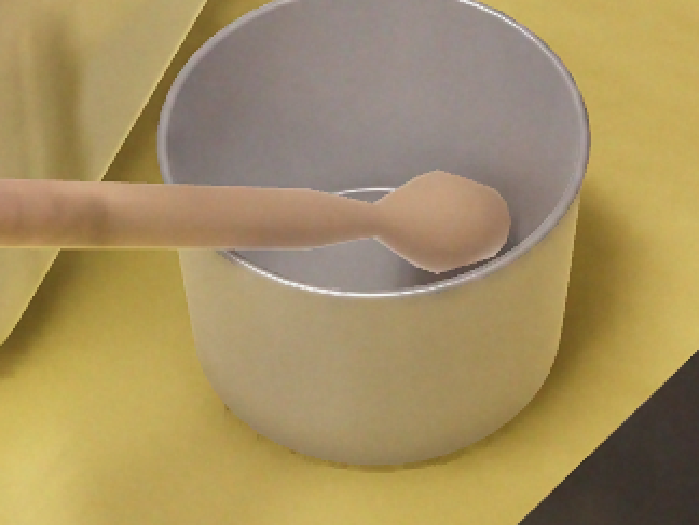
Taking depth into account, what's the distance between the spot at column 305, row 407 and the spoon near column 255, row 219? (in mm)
58 millimeters

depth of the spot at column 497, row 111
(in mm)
753 millimeters.

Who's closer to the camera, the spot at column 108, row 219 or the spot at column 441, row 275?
The spot at column 108, row 219.

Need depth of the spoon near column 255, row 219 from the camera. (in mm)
Close to 679 millimeters.

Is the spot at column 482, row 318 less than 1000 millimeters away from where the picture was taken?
yes

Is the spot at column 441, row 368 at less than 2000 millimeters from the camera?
yes

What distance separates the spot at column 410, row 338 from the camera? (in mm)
689 millimeters, roughly.

